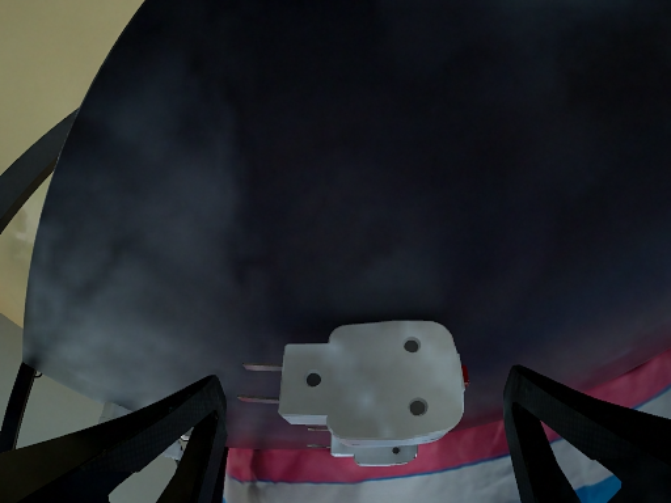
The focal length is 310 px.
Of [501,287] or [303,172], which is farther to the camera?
[501,287]

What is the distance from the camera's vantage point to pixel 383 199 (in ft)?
0.232

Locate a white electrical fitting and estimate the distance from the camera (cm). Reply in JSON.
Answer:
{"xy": [392, 366], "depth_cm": 9.7}

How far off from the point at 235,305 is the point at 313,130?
0.071 metres

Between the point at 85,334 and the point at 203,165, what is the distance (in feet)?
0.521

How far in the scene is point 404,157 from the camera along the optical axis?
0.062 metres

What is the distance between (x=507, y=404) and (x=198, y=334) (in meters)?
0.123

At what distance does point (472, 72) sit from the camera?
0.047 m

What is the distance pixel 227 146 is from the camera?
6.0cm

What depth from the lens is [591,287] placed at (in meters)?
0.097

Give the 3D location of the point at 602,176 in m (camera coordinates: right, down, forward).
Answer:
(0.071, -0.020, 0.060)

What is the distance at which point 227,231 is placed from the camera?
0.258 ft

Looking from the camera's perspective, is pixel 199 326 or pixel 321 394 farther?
pixel 199 326

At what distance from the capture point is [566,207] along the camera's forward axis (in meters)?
0.069

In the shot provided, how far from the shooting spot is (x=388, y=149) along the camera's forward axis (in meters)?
0.061

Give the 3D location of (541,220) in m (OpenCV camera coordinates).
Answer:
(0.057, -0.008, 0.073)

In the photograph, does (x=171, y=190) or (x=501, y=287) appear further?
(x=501, y=287)

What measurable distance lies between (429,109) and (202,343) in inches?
5.15
